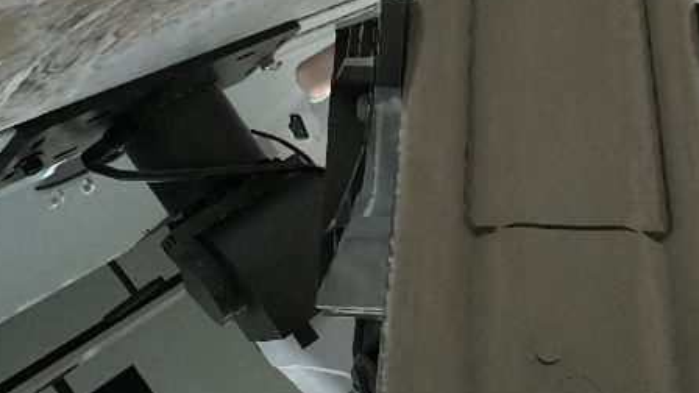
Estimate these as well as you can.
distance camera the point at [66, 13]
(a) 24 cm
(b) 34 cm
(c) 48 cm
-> (b) 34 cm
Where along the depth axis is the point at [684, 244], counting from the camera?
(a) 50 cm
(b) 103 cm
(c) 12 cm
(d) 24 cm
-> (c) 12 cm
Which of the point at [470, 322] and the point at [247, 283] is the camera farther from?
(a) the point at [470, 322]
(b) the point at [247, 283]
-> (b) the point at [247, 283]
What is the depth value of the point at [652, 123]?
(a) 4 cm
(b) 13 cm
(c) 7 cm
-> (b) 13 cm
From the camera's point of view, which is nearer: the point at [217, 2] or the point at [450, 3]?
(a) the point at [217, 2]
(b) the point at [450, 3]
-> (b) the point at [450, 3]
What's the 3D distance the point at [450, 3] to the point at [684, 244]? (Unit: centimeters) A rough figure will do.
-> 5 cm
